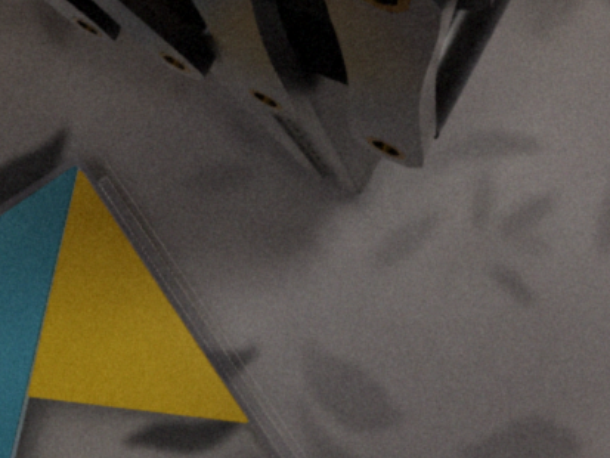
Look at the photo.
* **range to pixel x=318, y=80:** 10.4 cm
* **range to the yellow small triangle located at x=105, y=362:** 15.8 cm
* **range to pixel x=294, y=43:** 10.4 cm
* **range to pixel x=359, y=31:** 6.8 cm
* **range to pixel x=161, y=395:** 15.8 cm
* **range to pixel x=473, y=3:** 6.3 cm
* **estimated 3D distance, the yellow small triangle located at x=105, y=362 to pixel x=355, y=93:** 9.8 cm
